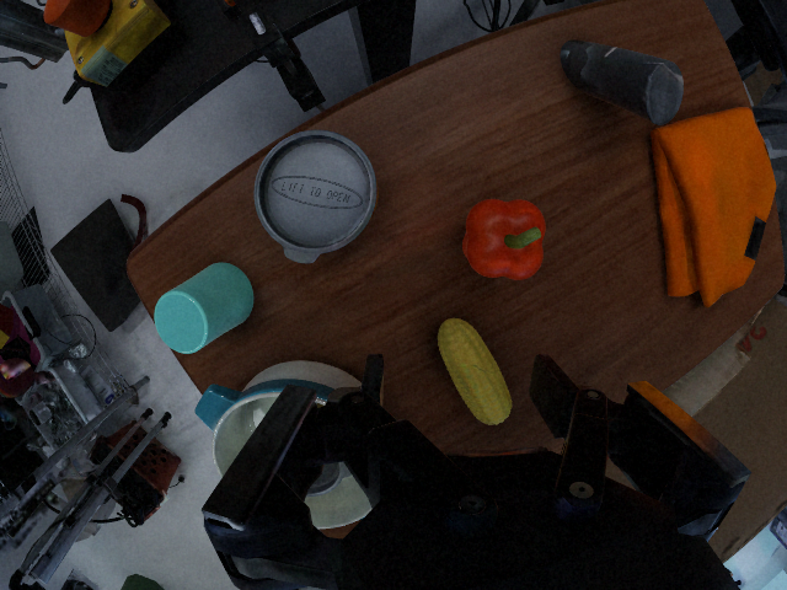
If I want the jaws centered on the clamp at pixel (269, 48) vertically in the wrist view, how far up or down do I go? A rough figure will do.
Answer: That's 18 centimeters up, gripper frame.
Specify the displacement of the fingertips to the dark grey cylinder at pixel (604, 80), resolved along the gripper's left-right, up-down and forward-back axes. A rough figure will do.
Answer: The fingertips need to go 10 centimeters to the right, 16 centimeters up and 6 centimeters forward.
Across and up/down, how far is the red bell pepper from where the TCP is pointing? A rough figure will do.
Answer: 3 centimeters to the right and 6 centimeters up, then it's aligned.
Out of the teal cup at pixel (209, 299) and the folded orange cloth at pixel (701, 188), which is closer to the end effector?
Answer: Nearer: the teal cup
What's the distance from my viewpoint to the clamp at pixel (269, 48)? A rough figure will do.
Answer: 18 centimeters, roughly.
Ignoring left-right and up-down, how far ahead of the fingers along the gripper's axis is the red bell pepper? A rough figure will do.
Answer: 2 centimeters.
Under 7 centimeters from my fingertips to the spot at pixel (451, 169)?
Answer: no
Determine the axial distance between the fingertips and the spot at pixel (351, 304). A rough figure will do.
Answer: 9 centimeters.
